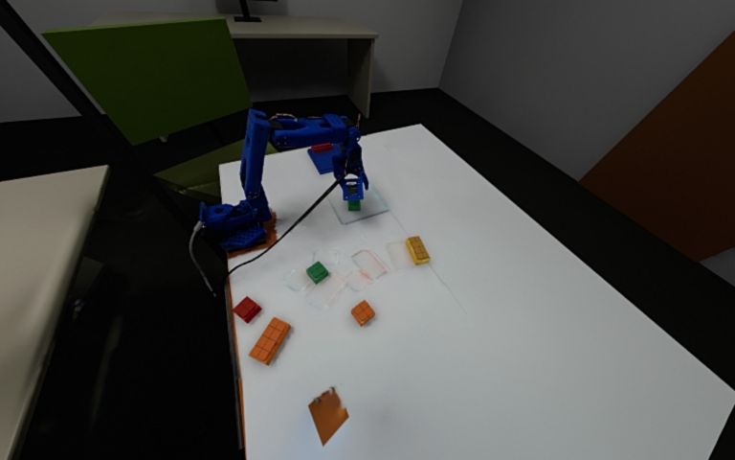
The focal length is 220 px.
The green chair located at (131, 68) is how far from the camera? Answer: 79.5 centimeters
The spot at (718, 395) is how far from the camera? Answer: 37.3 centimeters
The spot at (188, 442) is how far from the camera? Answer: 79.6 centimeters
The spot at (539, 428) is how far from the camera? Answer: 32.7 centimeters
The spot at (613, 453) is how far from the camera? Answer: 31.6 centimeters
